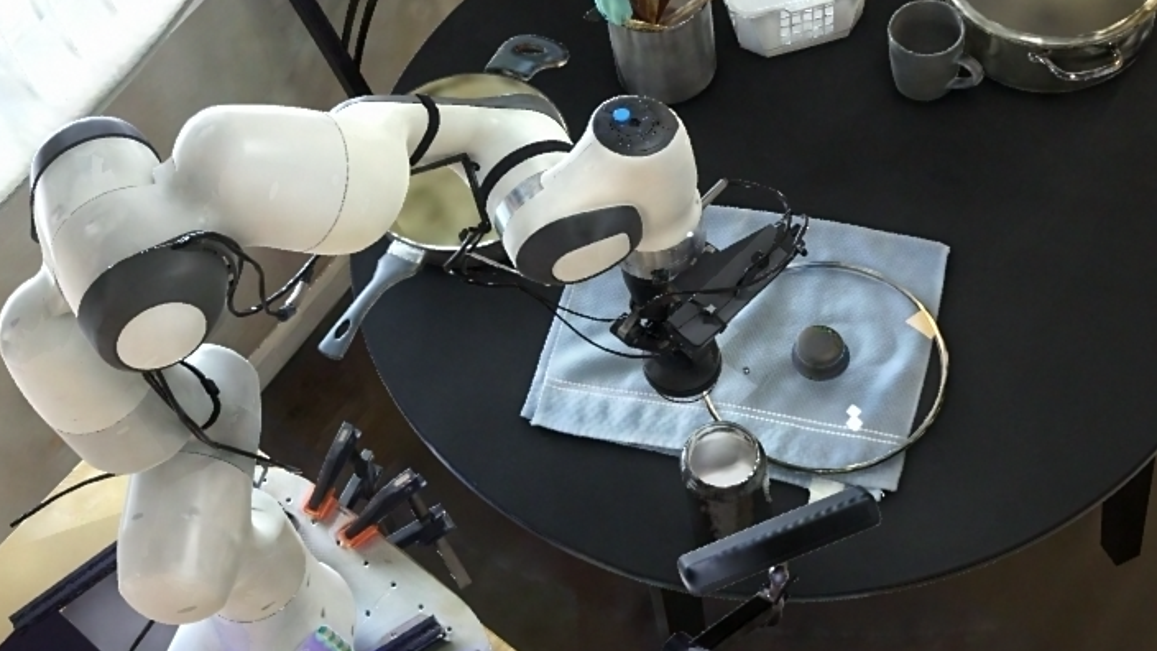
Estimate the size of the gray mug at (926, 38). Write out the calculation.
Real size ≈ 11.9 cm
Edge pixels: (914, 1), (944, 93)
Size in the image = √((944 - 914)² + (93 - 1)²) = 97 px
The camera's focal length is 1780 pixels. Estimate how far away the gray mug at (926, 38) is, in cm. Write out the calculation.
Distance = focal length × real size / size in the image = 1780 × 11.9 / 97 = 218.4 cm
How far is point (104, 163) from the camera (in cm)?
133.1
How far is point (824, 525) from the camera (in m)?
1.403
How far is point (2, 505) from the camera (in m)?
2.691
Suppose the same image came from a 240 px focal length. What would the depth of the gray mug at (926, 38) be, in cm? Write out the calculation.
Distance = focal length × real size / size in the image = 240 × 11.9 / 97 = 29.4 cm
